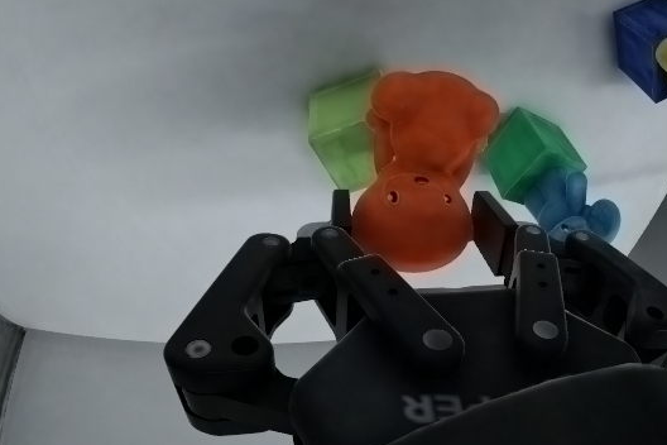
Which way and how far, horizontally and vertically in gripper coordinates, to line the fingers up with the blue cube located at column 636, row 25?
right: 17.5 cm / up: 9.9 cm
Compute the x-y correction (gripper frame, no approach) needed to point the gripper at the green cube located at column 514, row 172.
right: 10.0 cm / down: 2.0 cm
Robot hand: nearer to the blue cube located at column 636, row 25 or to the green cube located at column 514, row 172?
the green cube
